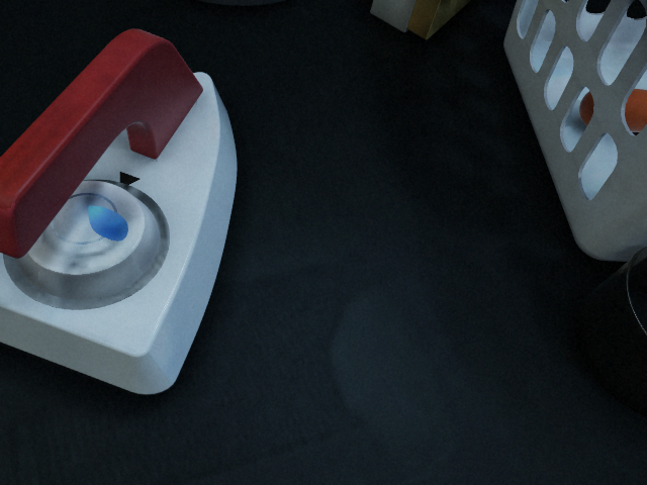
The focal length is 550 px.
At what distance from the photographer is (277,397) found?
0.584 ft

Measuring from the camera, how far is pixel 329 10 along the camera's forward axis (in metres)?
0.30

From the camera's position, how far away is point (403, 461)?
0.17 metres

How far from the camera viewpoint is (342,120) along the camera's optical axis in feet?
0.83

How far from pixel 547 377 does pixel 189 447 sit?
126mm

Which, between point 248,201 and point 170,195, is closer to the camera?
point 170,195

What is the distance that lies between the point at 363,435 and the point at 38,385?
0.332 feet

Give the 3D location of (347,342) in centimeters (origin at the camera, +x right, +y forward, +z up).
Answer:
(0.8, 19.3, -3.5)

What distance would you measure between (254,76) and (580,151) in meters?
0.15

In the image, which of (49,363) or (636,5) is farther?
(636,5)

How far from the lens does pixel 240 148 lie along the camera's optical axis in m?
0.23

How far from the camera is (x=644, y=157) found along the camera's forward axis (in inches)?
7.19

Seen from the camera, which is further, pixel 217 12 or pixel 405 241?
pixel 217 12

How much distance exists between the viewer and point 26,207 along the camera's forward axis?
0.12m

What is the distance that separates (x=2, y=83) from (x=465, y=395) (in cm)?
22.2

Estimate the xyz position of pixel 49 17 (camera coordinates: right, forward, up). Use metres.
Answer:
(-0.128, 0.258, 0.105)

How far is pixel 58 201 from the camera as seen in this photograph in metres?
0.13
